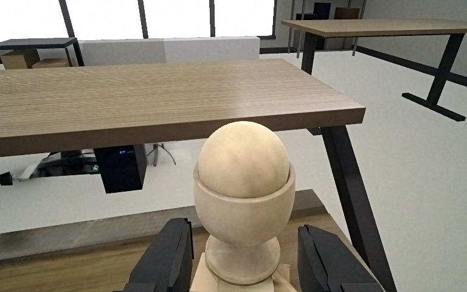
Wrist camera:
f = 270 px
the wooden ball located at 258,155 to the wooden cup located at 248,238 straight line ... 0.037 meters
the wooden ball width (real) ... 0.038 meters
